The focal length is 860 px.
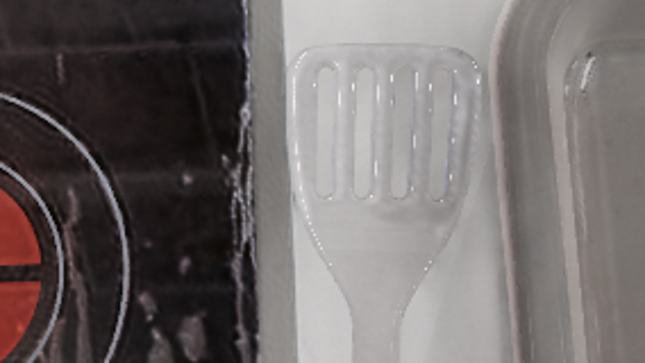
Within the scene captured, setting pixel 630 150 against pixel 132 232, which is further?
pixel 630 150

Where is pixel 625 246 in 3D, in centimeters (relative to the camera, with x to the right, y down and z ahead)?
(9.4, 2.0, 26.5)

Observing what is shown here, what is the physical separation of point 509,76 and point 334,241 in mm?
68

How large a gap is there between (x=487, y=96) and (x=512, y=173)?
2.1cm

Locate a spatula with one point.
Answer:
(373, 273)

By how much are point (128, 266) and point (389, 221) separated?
0.07 metres

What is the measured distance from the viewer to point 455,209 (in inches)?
6.35

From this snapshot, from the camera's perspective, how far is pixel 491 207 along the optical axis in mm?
204

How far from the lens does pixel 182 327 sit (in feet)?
0.65

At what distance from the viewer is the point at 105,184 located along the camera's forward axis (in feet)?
0.67

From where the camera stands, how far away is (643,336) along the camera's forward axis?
26.2 centimetres

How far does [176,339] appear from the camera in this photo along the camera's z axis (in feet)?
0.65

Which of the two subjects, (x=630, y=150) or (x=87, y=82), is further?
(x=630, y=150)

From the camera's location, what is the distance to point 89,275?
20.1 cm

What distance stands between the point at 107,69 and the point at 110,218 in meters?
0.04

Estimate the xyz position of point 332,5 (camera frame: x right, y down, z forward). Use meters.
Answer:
(0.003, -0.043, 0.212)

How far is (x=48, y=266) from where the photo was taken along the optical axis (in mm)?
201
